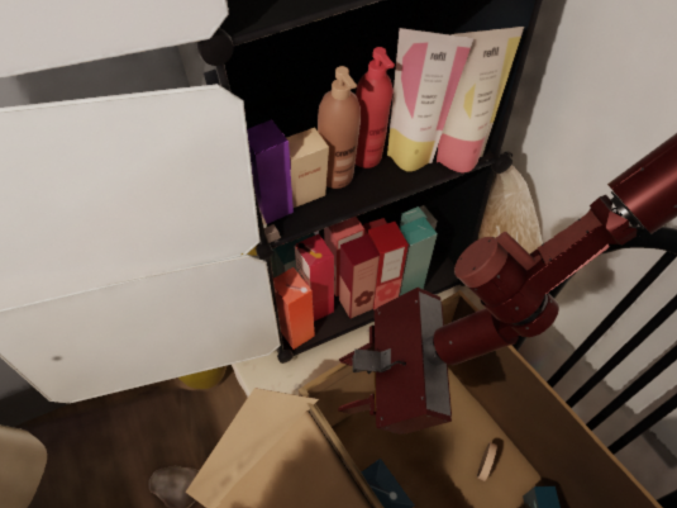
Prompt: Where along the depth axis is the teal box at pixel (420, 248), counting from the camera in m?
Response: 1.042

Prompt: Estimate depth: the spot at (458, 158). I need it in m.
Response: 0.905

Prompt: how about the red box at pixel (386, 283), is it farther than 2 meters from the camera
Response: no

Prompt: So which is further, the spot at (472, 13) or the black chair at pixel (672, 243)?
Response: spot at (472, 13)

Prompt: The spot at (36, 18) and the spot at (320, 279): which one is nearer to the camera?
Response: spot at (36, 18)

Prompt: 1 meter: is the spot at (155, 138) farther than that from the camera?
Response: no

